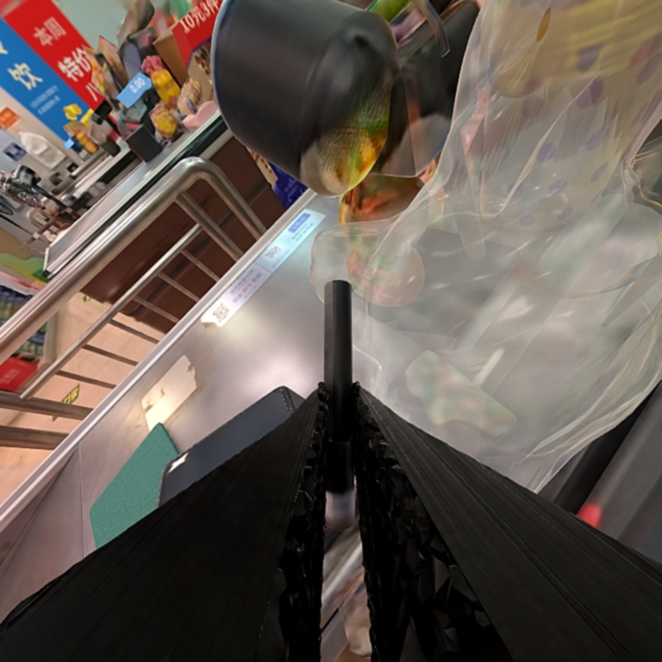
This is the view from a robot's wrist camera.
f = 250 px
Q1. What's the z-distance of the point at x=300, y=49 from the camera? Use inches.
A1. Roughly 3.9 inches

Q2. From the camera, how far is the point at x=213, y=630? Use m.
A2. Roughly 0.017 metres

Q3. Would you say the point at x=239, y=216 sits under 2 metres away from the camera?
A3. Yes

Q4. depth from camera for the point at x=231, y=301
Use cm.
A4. Roughly 50.9 centimetres

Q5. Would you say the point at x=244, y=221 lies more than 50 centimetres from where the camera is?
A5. Yes

